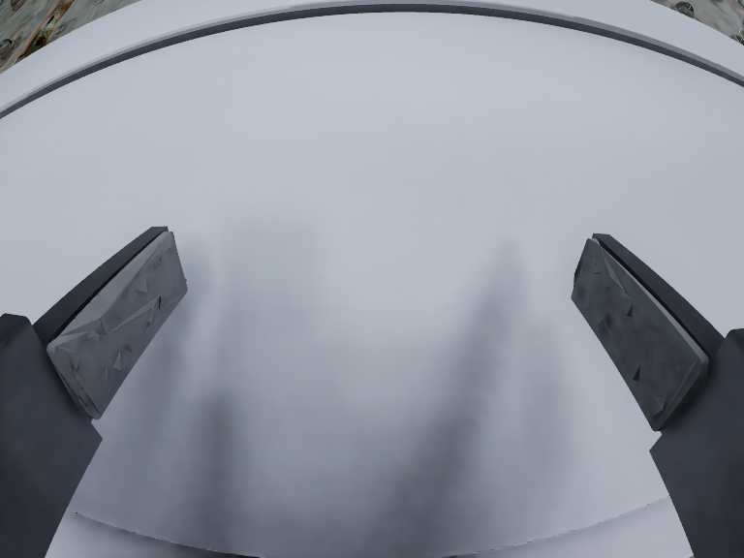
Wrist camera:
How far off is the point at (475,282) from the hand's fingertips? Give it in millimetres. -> 42 mm
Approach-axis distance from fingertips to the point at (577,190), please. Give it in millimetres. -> 46 mm
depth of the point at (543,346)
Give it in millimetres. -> 98 mm
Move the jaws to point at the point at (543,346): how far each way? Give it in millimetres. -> right by 49 mm, down by 34 mm
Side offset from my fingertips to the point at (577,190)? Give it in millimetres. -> right by 66 mm
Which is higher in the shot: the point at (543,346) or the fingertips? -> the fingertips
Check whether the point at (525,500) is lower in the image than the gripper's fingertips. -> yes
